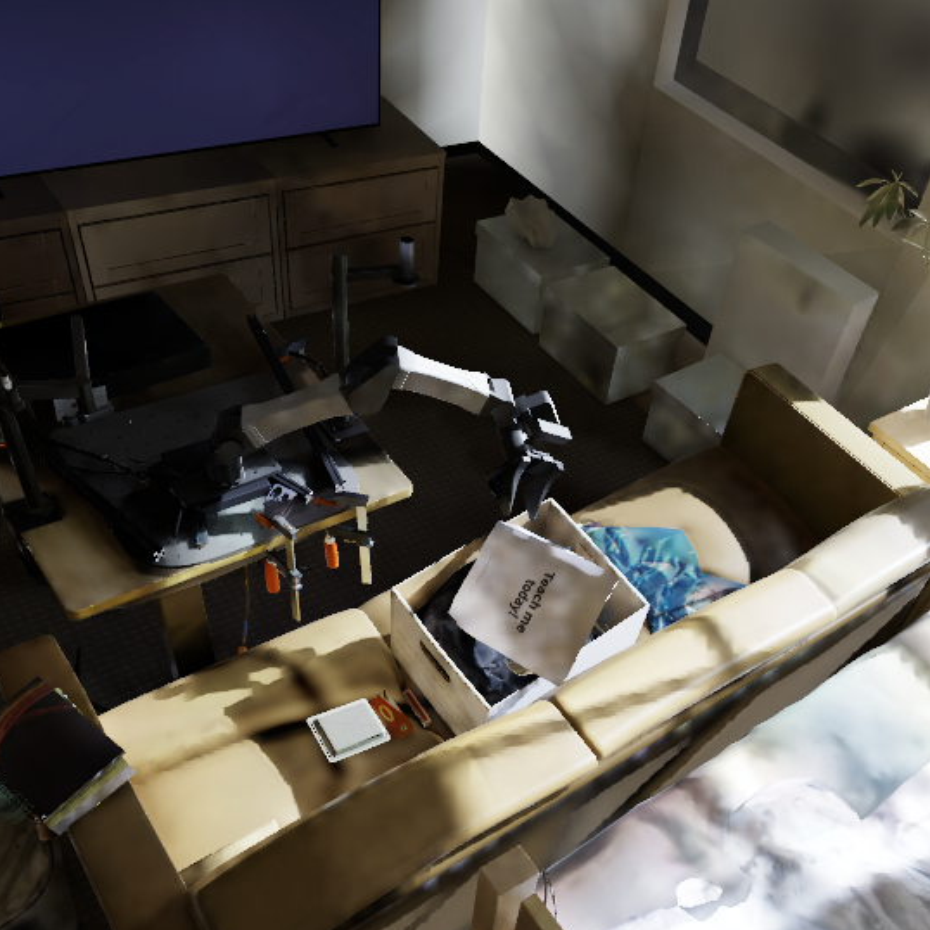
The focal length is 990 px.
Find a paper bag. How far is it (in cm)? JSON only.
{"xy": [533, 588], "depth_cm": 187.3}
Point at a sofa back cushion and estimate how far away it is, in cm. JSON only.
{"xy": [452, 787], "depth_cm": 146.2}
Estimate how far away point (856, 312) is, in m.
3.018
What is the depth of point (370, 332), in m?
3.548
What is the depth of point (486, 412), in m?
1.889
